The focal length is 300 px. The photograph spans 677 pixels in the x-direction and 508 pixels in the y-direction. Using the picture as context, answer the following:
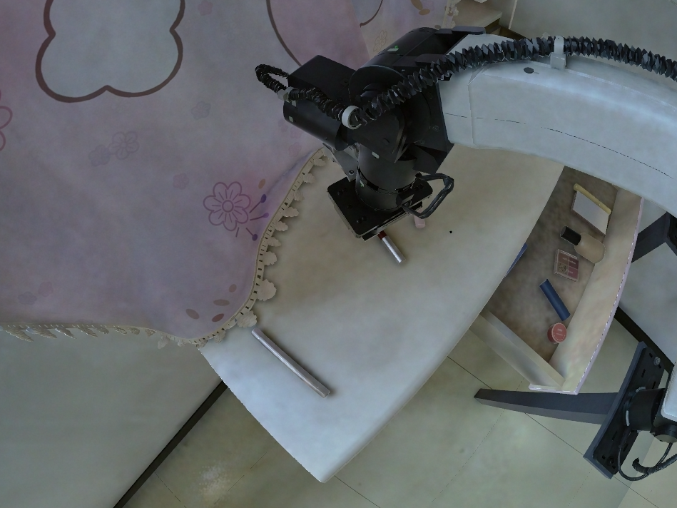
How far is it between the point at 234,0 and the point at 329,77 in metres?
0.154

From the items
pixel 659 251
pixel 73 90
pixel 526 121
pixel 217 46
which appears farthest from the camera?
pixel 659 251

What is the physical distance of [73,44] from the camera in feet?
0.445

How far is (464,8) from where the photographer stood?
1.560 feet

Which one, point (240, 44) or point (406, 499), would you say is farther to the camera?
point (406, 499)

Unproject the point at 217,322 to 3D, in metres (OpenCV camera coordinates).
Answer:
(-0.160, 0.090, 0.374)

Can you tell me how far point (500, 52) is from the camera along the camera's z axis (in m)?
0.100

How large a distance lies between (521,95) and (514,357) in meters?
0.438

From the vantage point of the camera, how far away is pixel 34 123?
0.148 meters

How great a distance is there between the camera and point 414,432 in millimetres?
927

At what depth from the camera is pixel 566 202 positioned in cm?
55.1

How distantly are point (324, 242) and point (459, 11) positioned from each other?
1.891ft

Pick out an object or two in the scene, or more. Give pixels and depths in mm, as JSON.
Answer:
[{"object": "beige foundation bottle", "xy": [590, 249], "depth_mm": 468}, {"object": "flat rectangular box", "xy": [583, 214], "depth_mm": 522}, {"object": "eyeshadow palette", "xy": [563, 269], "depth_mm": 486}]

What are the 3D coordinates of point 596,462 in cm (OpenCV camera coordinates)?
(37.2, 29.7, 24.8)

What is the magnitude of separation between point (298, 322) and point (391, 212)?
0.601 feet

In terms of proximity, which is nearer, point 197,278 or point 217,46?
point 217,46

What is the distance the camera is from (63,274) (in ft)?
0.736

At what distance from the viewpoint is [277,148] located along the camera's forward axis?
0.414 metres
